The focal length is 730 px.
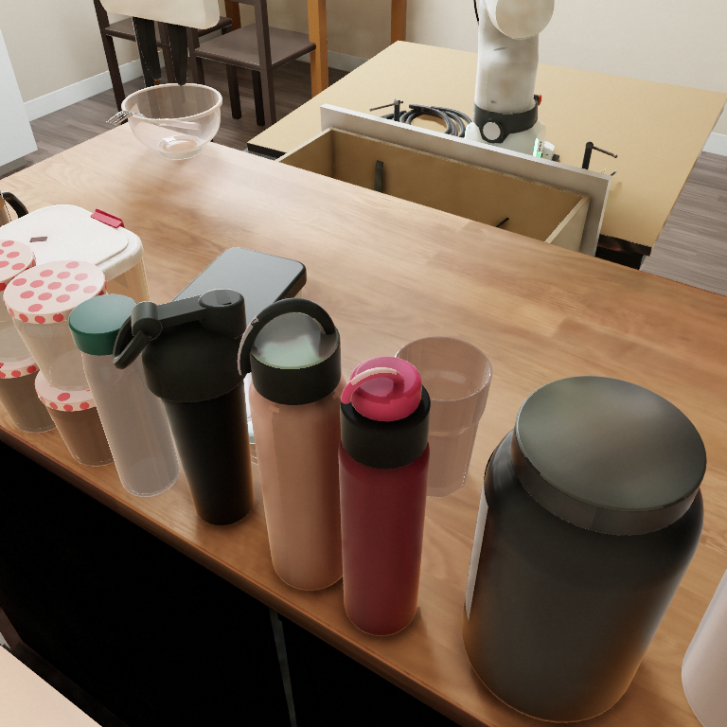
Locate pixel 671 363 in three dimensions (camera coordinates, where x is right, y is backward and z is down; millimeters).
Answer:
(344, -817, -1)

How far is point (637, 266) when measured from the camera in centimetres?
130.3

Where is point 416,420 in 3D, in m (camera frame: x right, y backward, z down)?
(0.031, -0.427, 0.033)

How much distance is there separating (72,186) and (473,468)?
805mm

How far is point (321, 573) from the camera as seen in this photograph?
58.1cm

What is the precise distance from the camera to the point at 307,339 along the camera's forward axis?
465 millimetres

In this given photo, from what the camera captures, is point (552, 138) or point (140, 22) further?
point (552, 138)

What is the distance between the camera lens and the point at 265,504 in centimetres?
55.0

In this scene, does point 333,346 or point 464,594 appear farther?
point 464,594

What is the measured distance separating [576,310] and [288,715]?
57.7 cm

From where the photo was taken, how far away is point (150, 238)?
102.3 cm

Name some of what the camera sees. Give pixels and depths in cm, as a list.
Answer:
- red bottle (387, 598): 53.1 cm
- black shaker bottle (209, 481): 60.3 cm

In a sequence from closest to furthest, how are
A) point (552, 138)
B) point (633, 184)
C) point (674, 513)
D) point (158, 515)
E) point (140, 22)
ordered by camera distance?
point (674, 513), point (158, 515), point (140, 22), point (633, 184), point (552, 138)

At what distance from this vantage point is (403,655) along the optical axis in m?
0.558

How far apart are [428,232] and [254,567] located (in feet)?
1.896

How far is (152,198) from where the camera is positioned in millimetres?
1111

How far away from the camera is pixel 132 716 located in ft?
4.319

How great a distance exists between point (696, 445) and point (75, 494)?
0.634 m
